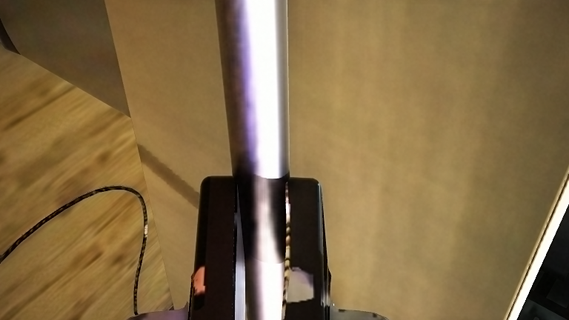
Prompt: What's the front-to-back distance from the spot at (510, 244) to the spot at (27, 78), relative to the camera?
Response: 91.0 cm behind.

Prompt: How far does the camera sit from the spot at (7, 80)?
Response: Looks like 101.1 cm.

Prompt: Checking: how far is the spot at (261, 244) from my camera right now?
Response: Estimated at 12.6 cm.

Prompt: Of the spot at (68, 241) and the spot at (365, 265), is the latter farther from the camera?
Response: Nope

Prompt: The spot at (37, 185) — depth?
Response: Roughly 115.7 cm from the viewpoint.

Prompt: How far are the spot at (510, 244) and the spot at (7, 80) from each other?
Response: Straight line: 100.5 cm.

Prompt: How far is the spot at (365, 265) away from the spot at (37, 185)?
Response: Estimated: 108.9 cm.

